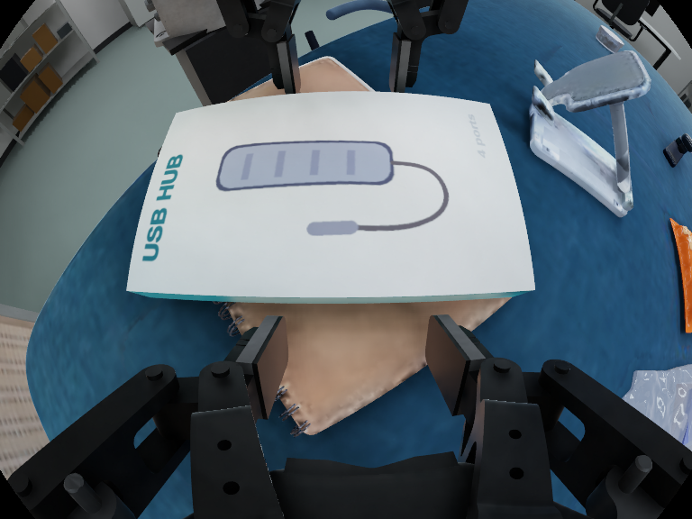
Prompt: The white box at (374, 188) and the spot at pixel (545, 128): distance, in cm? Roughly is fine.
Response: It's about 17 cm.

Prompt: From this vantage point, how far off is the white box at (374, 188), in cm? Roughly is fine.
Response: 12 cm, roughly.

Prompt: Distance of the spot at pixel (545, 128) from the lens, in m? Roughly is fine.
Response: Its depth is about 0.16 m.

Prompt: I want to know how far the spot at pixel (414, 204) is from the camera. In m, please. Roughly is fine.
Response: Its depth is about 0.12 m.

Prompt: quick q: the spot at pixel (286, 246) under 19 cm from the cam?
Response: yes

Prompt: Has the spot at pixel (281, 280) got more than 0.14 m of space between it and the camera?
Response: no

